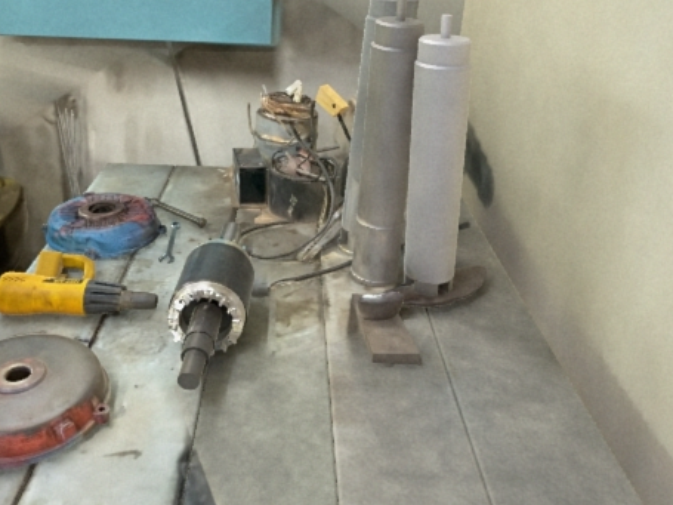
what is distance of the motor rotor at (224, 307) to the camera
Reply in plain English.
40.0 inches, roughly.

Which is nearest the camera out of point (468, 178) and the tall light-grey cylinder at (440, 191)? Reply in plain English.
Pretty sure it's the tall light-grey cylinder at (440, 191).

What's the camera depth reading for point (663, 77)? Reply in plain English.
Close to 39.7 inches.

Point (630, 274) and point (222, 418): which of them is farther from the lens? Reply in plain English.
Point (630, 274) is further.

